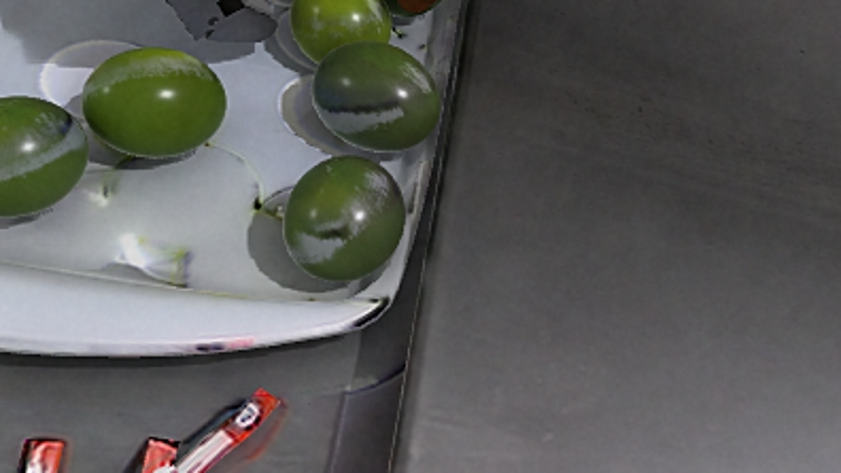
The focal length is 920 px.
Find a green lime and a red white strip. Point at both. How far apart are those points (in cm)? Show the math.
Green lime: at (9, 170), depth ≈ 34.6 cm
Red white strip: at (39, 463), depth ≈ 31.8 cm
Difference across the image ≈ 10.4 cm
Depth difference = 34.6 - 31.8 = 2.8 cm
Distance = √(difference across the image² + depth difference²) = √(10.4² + 2.8²) = 10.8 cm
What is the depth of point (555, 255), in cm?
36.9
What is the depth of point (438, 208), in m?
0.374
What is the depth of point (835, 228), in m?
0.406
